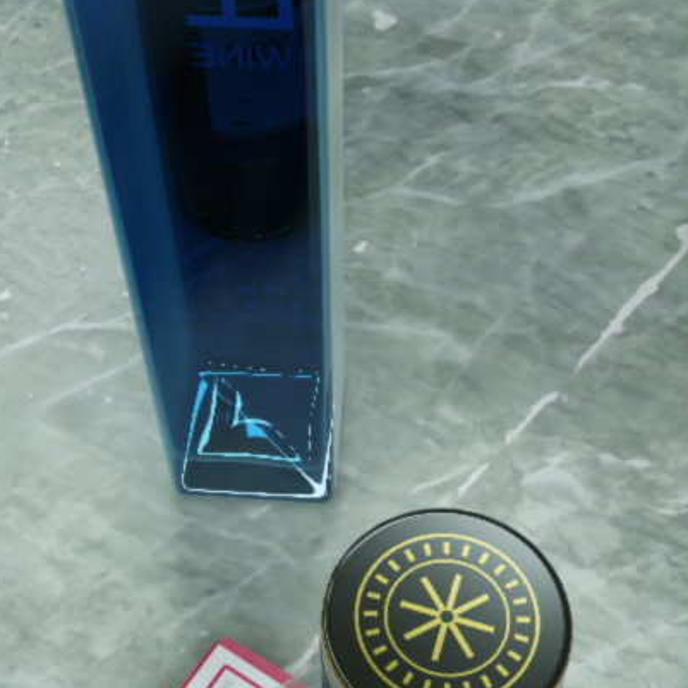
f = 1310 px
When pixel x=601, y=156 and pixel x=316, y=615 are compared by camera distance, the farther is pixel x=601, y=156.
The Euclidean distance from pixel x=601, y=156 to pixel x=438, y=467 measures seventeen centimetres.
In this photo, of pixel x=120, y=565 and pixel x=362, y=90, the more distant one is pixel x=362, y=90.
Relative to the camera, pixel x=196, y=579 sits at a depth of forty-five centimetres.
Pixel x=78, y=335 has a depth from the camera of fifty-one centimetres.
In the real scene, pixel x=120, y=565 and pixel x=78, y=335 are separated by ten centimetres, point to point.
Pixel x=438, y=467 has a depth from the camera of forty-eight centimetres.
